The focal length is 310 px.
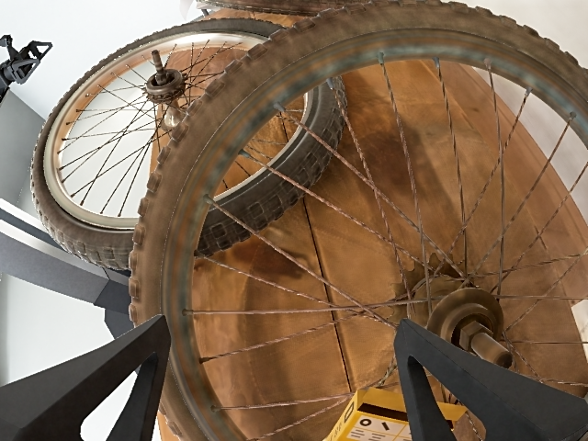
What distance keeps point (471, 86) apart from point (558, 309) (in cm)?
77.9

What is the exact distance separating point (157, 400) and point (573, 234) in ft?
2.71

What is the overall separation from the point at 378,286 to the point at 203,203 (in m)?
0.19

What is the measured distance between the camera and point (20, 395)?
0.125 feet

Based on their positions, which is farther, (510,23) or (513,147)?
(513,147)

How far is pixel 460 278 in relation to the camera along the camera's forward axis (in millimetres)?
204

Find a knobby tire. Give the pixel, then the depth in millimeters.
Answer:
(111, 243), 271 millimeters

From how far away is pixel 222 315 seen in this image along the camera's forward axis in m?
0.34

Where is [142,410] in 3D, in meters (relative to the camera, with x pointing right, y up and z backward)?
(-0.050, -0.063, -0.079)

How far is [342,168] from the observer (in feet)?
1.22

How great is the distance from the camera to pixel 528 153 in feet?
2.05

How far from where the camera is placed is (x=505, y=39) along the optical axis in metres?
0.17

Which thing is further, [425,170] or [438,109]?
[438,109]

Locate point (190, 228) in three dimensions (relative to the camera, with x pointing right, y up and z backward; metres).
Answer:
(-0.076, -0.006, -0.216)

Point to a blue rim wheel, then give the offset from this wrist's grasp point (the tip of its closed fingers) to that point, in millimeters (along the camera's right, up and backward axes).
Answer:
(231, 104), offset (-41, 126, -99)

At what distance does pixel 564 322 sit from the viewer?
0.703 ft

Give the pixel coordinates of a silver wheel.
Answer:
[164, 92]

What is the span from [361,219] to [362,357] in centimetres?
15.0

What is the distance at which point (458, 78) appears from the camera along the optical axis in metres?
0.79

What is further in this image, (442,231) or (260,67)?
(442,231)
